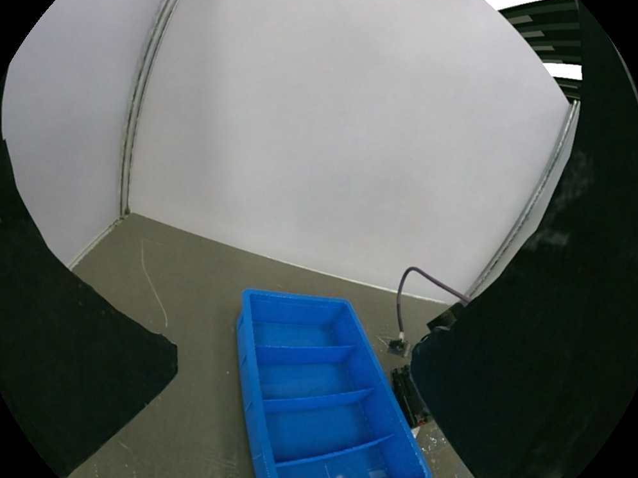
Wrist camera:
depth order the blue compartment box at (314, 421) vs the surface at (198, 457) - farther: The blue compartment box at (314, 421).
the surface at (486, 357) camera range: 38 mm.
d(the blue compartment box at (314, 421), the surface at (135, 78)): 750 mm.
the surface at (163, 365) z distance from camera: 66 mm.
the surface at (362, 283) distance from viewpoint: 703 mm.
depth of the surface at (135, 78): 351 mm.
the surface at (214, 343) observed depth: 344 mm.
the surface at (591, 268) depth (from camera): 17 mm.
